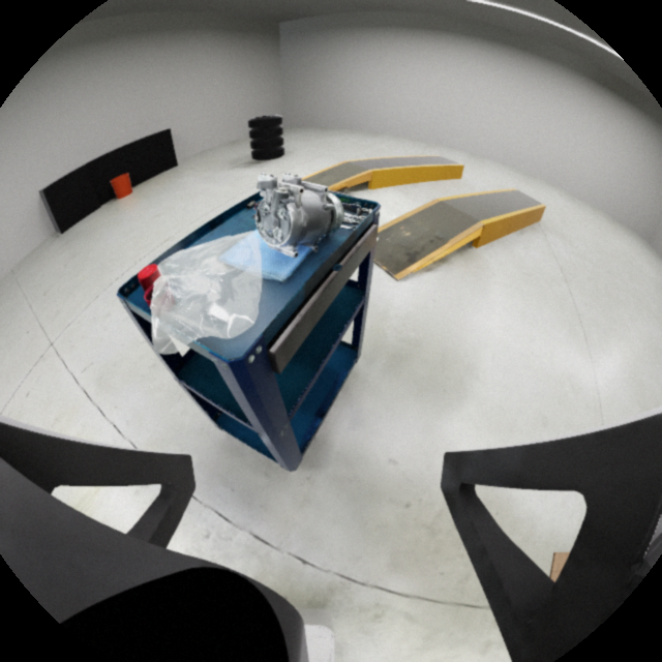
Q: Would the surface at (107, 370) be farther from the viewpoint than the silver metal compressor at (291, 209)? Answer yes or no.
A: yes
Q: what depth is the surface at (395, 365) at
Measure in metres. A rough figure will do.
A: approximately 1.33 metres
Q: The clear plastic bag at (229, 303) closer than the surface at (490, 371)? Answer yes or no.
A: yes
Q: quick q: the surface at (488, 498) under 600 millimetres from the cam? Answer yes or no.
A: no
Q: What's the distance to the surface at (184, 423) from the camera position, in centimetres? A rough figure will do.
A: approximately 109 centimetres
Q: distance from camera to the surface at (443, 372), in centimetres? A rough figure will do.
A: approximately 130 centimetres
